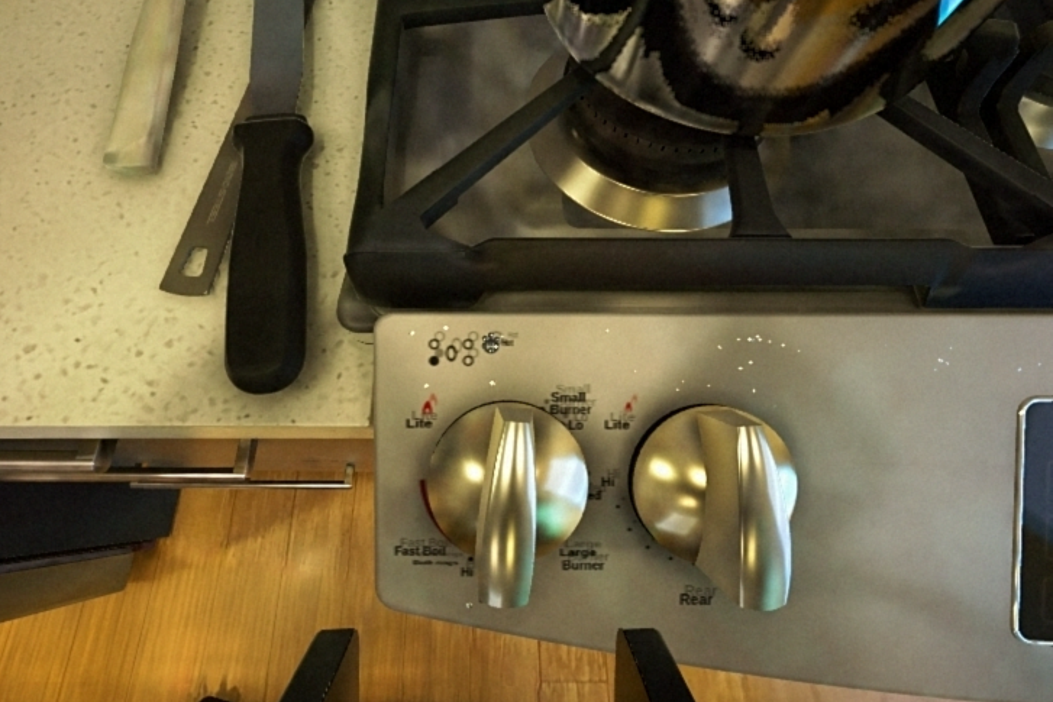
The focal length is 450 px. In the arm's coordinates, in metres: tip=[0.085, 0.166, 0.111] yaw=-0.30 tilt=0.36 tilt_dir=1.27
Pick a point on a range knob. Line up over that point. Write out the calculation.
Range knob: pixel (516, 450)
Going straight down, the gripper lands at: (494, 584)
Gap right in the image ≈ 0.006 m
Gap up in the image ≈ 0.042 m
Image right, in the arm's axes = (cos(yaw), sin(yaw)) = (cos(-0.30), sin(-0.30)) = (0.955, -0.296)
Image up, in the arm's axes = (-sin(yaw), cos(yaw)) = (0.296, 0.955)
Move = gap right × image right + gap up × image up = 0.006 × (0.955, -0.296) + 0.042 × (0.296, 0.955) = (0.018, 0.038) m
Goal = tip + move = (0.085, 0.166) + (0.018, 0.038) = (0.103, 0.204) m
Distance to move = √(0.018² + 0.038²) = 0.042 m
Lined up before the move (within 0.02 m)? 0.042 ≥ 0.02, so no
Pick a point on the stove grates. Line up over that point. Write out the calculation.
Stove grates: pixel (377, 242)
Going straight down, the gripper lands at: (494, 584)
Gap right in the image ≈ -0.041 m
Gap up in the image ≈ 0.111 m
Image right, in the arm's axes = (cos(yaw), sin(yaw)) = (cos(-0.30), sin(-0.30)) = (0.955, -0.296)
Image up, in the arm's axes = (-sin(yaw), cos(yaw)) = (0.296, 0.955)
Move = gap right × image right + gap up × image up = -0.041 × (0.955, -0.296) + 0.111 × (0.296, 0.955) = (-0.006, 0.118) m
Goal = tip + move = (0.085, 0.166) + (-0.006, 0.118) = (0.079, 0.284) m
Distance to move = √((-0.006)² + 0.118²) = 0.118 m
Lined up before the move (within 0.02 m)? 0.118 ≥ 0.02, so no
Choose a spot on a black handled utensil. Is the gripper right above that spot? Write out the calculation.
Black handled utensil: pixel (286, 141)
Going straight down, the gripper lands at: (494, 584)
Gap right in the image ≈ -0.094 m
Gap up in the image ≈ 0.179 m
Image right, in the arm's axes = (cos(yaw), sin(yaw)) = (cos(-0.30), sin(-0.30)) = (0.955, -0.296)
Image up, in the arm's axes = (-sin(yaw), cos(yaw)) = (0.296, 0.955)
Move = gap right × image right + gap up × image up = -0.094 × (0.955, -0.296) + 0.179 × (0.296, 0.955) = (-0.037, 0.199) m
Goal = tip + move = (0.085, 0.166) + (-0.037, 0.199) = (0.048, 0.365) m
Distance to move = √((-0.037)² + 0.199²) = 0.202 m
Lined up (within 0.02 m)? 0.202 ≥ 0.02, so no
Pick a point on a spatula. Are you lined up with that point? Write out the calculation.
Spatula: pixel (129, 119)
Going straight down, the gripper lands at: (494, 584)
Gap right in the image ≈ -0.174 m
Gap up in the image ≈ 0.197 m
Image right, in the arm's axes = (cos(yaw), sin(yaw)) = (cos(-0.30), sin(-0.30)) = (0.955, -0.296)
Image up, in the arm's axes = (-sin(yaw), cos(yaw)) = (0.296, 0.955)
Move = gap right × image right + gap up × image up = -0.174 × (0.955, -0.296) + 0.197 × (0.296, 0.955) = (-0.108, 0.240) m
Goal = tip + move = (0.085, 0.166) + (-0.108, 0.240) = (-0.023, 0.406) m
Distance to move = √((-0.108)² + 0.240²) = 0.263 m
Lined up (within 0.02 m)? 0.263 ≥ 0.02, so no
